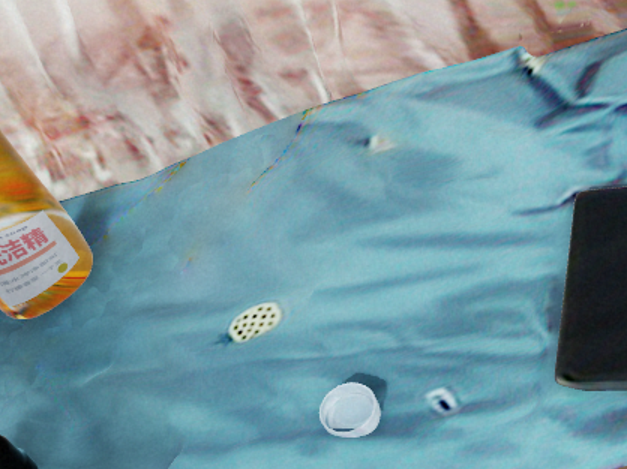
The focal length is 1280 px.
1. Quick sanity check: the black rectangular slab at pixel (617,264) more than 2 m out from the camera?
(A) No
(B) Yes
(A) No
2. Say the depth of the white round bottle cap at pixel (345,414).
(A) 0.86 m
(B) 0.45 m
(C) 0.24 m
(D) 1.65 m
(A) 0.86 m
3. Say whether the small black bottle cap at pixel (5,459) is located less than 0.4 m from the camera that shot this.
(A) No
(B) Yes
(A) No
